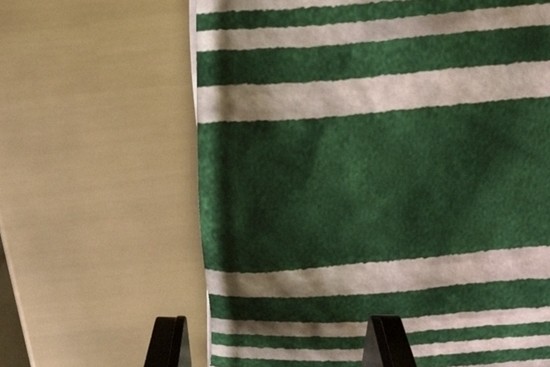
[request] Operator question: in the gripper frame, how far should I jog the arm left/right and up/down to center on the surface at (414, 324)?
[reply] Right 5.3 cm, then down 4.8 cm.
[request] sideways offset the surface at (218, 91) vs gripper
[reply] Left 1.8 cm.
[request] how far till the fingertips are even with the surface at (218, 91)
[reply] Around 6.2 cm.
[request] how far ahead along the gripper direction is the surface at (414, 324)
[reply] Around 4.4 cm.
